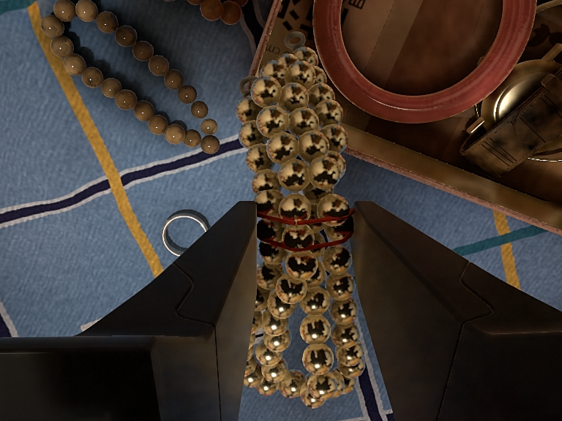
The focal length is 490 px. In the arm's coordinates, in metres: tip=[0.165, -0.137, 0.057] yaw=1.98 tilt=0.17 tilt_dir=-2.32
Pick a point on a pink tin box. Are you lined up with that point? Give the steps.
Pink tin box: at (527, 207)
Where the gripper would land: (295, 128)
Offset right in the image ≈ 0.092 m
Offset up in the image ≈ -0.024 m
Image right, in the arm's axes = (cos(yaw), sin(yaw)) = (cos(1.98), sin(1.98)) = (-0.398, 0.917)
Image up, in the arm's axes = (-sin(yaw), cos(yaw)) = (-0.917, -0.398)
Move = offset right × image right + offset up × image up = 0.092 × (-0.398, 0.917) + (-0.024) × (-0.917, -0.398) = (-0.015, 0.094) m
Goal = tip + move = (0.165, -0.137) + (-0.015, 0.094) = (0.150, -0.043) m
Length of the move = √((-0.015)² + 0.094²) = 0.095 m
Lined up (within 0.02 m)? 0.095 ≥ 0.02, so no
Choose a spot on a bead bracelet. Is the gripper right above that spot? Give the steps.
Bead bracelet: at (50, 23)
Where the gripper would land: (295, 128)
Offset right in the image ≈ -0.094 m
Offset up in the image ≈ 0.041 m
Image right, in the arm's axes = (cos(yaw), sin(yaw)) = (cos(1.98), sin(1.98)) = (-0.398, 0.917)
Image up, in the arm's axes = (-sin(yaw), cos(yaw)) = (-0.917, -0.398)
Move = offset right × image right + offset up × image up = -0.094 × (-0.398, 0.917) + 0.041 × (-0.917, -0.398) = (0.000, -0.103) m
Goal = tip + move = (0.165, -0.137) + (0.000, -0.103) = (0.165, -0.240) m
Length of the move = √(0.000² + (-0.103)²) = 0.103 m
Lined up (within 0.02 m)? 0.103 ≥ 0.02, so no
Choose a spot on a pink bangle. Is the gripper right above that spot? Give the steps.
Pink bangle: at (430, 104)
Where the gripper would land: (295, 128)
Offset right in the image ≈ 0.051 m
Offset up in the image ≈ 0.014 m
Image right, in the arm's axes = (cos(yaw), sin(yaw)) = (cos(1.98), sin(1.98)) = (-0.398, 0.917)
Image up, in the arm's axes = (-sin(yaw), cos(yaw)) = (-0.917, -0.398)
Move = offset right × image right + offset up × image up = 0.051 × (-0.398, 0.917) + 0.014 × (-0.917, -0.398) = (-0.033, 0.041) m
Goal = tip + move = (0.165, -0.137) + (-0.033, 0.041) = (0.132, -0.096) m
Length of the move = √((-0.033)² + 0.041²) = 0.053 m
Lined up (within 0.02 m)? 0.053 ≥ 0.02, so no
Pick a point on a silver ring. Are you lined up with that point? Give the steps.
Silver ring: at (165, 228)
Where the gripper would land: (295, 128)
Offset right in the image ≈ -0.059 m
Offset up in the image ≈ -0.046 m
Image right, in the arm's axes = (cos(yaw), sin(yaw)) = (cos(1.98), sin(1.98)) = (-0.398, 0.917)
Image up, in the arm's axes = (-sin(yaw), cos(yaw)) = (-0.917, -0.398)
Move = offset right × image right + offset up × image up = -0.059 × (-0.398, 0.917) + (-0.046) × (-0.917, -0.398) = (0.066, -0.036) m
Goal = tip + move = (0.165, -0.137) + (0.066, -0.036) = (0.231, -0.173) m
Length of the move = √(0.066² + (-0.036)²) = 0.075 m
Lined up (within 0.02 m)? 0.075 ≥ 0.02, so no
